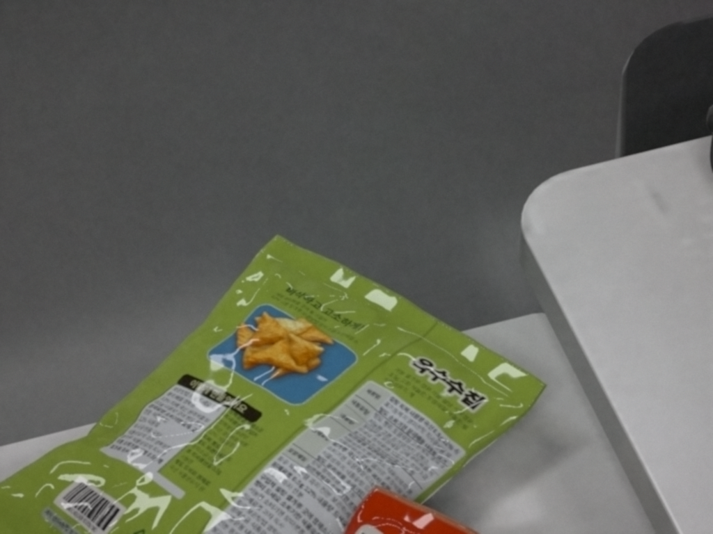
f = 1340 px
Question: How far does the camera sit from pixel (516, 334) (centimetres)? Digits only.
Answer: 68.6

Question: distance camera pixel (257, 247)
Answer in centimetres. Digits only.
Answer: 178.9

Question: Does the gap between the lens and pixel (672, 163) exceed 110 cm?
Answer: no

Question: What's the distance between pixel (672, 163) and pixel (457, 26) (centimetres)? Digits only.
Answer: 143.2

